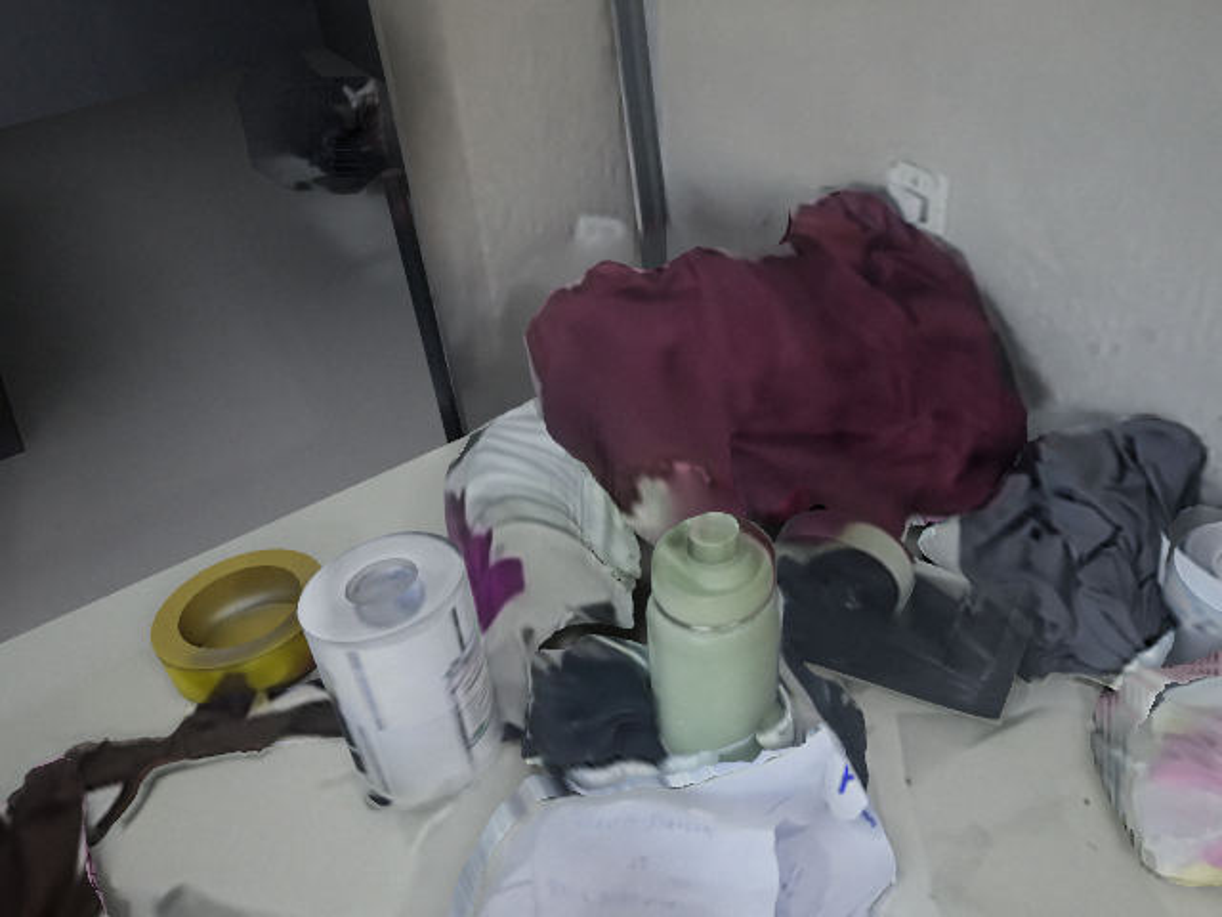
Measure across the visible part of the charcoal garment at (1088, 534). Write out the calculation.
True size: about 17.2 cm
Opposite edges: (1020, 450), (1174, 639)
Apparent size = sqrt((1174 - 1020)^2 + (639 - 450)^2) = 244 px
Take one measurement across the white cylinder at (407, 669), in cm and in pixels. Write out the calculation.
True size: about 9.3 cm
Opposite edges: (330, 699), (481, 641)
Apparent size = sqrt((481 - 330)^2 + (699 - 641)^2) = 162 px
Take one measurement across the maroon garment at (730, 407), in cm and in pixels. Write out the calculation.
True size: about 37.1 cm
Opposite edges: (571, 456), (1002, 326)
Apparent size = sqrt((1002 - 571)^2 + (456 - 326)^2) = 450 px
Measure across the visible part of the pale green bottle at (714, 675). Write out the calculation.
True size: about 7.5 cm
Opposite edges: (651, 679), (778, 673)
Apparent size = sqrt((778 - 651)^2 + (679 - 673)^2) = 127 px
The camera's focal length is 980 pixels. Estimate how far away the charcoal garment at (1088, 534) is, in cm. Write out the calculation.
Distance = focal length * true size / apparent size = 980 * 17.2 / 244 = 69.1 cm
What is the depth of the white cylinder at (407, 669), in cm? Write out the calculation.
Distance = focal length * true size / apparent size = 980 * 9.3 / 162 = 56.3 cm
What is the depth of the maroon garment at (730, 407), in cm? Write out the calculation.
Distance = focal length * true size / apparent size = 980 * 37.1 / 450 = 80.8 cm
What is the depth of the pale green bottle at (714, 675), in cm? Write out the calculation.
Distance = focal length * true size / apparent size = 980 * 7.5 / 127 = 57.9 cm
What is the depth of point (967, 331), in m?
0.801
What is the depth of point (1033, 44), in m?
0.686
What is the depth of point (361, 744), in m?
0.592
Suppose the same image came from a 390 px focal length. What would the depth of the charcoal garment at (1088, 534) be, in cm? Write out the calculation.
Distance = focal length * true size / apparent size = 390 * 17.2 / 244 = 27.5 cm
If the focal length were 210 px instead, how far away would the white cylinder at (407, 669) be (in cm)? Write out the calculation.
Distance = focal length * true size / apparent size = 210 * 9.3 / 162 = 12.1 cm
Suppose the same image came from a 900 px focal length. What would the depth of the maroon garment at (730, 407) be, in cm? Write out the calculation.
Distance = focal length * true size / apparent size = 900 * 37.1 / 450 = 74.2 cm
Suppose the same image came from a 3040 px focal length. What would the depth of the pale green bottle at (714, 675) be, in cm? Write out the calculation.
Distance = focal length * true size / apparent size = 3040 * 7.5 / 127 = 179.5 cm
